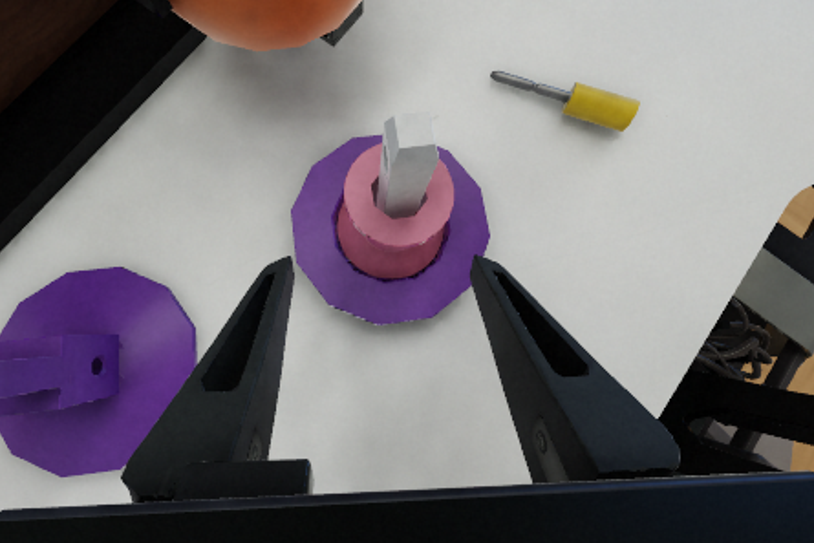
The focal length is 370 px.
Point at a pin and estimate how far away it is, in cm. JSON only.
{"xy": [577, 99], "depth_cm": 21.0}
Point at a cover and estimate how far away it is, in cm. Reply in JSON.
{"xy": [81, 412], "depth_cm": 17.1}
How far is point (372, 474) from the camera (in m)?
0.186
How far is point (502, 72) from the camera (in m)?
0.222
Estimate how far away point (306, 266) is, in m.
0.184
